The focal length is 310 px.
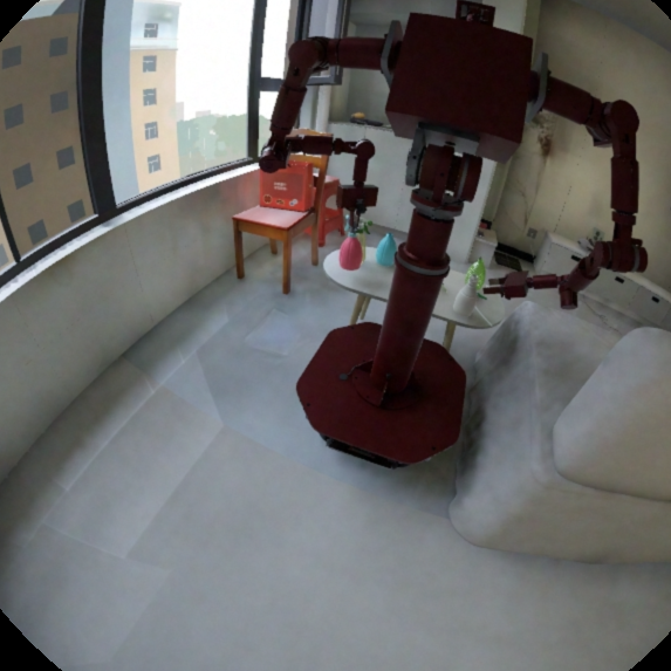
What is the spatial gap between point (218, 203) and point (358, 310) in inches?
42.80

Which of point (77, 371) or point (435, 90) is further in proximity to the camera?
point (77, 371)

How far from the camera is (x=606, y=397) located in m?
0.470

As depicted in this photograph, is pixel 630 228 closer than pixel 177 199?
Yes

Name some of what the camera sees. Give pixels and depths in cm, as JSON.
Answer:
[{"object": "wooden chair", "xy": [253, 224], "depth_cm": 159.3}, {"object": "red gift package", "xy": [298, 198], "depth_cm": 164.6}, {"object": "white plastic bottle", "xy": [465, 306], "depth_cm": 103.5}, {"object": "pink plastic bottle", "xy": [355, 253], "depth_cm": 111.0}]

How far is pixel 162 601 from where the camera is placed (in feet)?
1.942

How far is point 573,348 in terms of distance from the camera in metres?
0.959

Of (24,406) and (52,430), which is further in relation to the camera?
(52,430)

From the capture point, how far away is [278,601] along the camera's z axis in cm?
66.8

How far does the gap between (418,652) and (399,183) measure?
8.967 feet

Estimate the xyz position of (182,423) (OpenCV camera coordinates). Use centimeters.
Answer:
(-61.5, 35.4, 109.7)

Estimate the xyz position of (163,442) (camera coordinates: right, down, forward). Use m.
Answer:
(-0.670, 0.417, 1.022)

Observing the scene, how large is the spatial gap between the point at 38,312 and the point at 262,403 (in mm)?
1030

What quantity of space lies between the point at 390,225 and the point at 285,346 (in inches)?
61.48

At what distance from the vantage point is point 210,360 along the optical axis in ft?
4.459

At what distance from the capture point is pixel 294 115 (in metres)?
0.681

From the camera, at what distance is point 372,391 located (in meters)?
0.998

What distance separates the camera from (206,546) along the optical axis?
2.519 ft
